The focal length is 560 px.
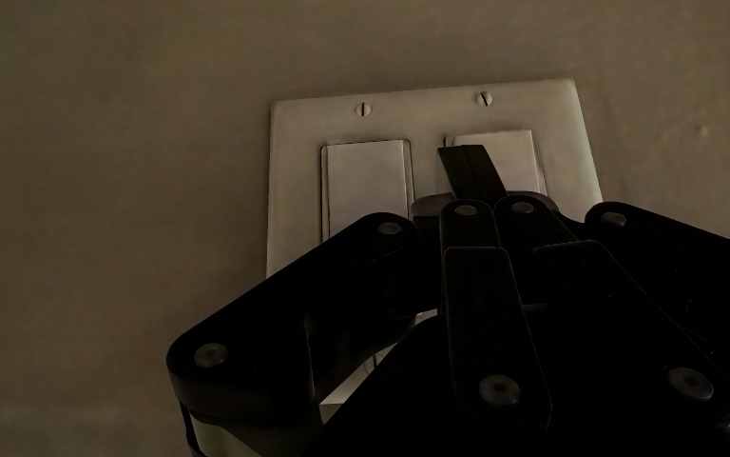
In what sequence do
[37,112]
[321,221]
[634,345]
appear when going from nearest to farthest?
[634,345], [321,221], [37,112]

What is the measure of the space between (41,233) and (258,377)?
0.167m

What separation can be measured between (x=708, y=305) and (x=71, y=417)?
18.5 centimetres

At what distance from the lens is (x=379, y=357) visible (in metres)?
0.178

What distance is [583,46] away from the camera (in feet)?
0.745

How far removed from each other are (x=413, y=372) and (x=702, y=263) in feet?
0.206

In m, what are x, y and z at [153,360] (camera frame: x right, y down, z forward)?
(-0.071, 0.044, 0.189)

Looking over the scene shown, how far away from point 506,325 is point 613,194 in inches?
5.31

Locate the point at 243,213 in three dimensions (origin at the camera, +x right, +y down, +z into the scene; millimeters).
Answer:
(-45, -5, 209)

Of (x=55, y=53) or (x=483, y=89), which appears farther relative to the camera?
(x=55, y=53)

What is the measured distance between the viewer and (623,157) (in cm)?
20.5

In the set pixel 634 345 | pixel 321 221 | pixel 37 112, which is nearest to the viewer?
pixel 634 345

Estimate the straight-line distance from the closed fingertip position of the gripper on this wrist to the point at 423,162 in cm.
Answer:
3.5

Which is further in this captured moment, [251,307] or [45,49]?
[45,49]

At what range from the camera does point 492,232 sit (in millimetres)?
116

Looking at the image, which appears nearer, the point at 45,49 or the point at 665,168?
the point at 665,168

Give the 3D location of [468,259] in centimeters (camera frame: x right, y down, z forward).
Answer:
(1.9, 0.6, 10.1)

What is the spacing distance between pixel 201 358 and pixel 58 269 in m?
0.146

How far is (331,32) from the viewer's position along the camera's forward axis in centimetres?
24.1

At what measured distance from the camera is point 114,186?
21.9cm

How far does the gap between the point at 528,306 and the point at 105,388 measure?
14.9cm

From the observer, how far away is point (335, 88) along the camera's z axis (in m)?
0.229

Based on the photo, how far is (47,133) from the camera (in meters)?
0.232

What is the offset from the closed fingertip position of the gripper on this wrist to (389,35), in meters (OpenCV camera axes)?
(-0.018, -0.066, 0.066)

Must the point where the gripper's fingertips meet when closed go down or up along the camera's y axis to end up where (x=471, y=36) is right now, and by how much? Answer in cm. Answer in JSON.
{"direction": "up", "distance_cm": 6.4}

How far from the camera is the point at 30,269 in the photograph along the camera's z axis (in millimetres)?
207

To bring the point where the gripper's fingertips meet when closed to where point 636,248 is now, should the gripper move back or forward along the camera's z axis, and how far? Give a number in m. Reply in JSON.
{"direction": "back", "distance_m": 0.055}
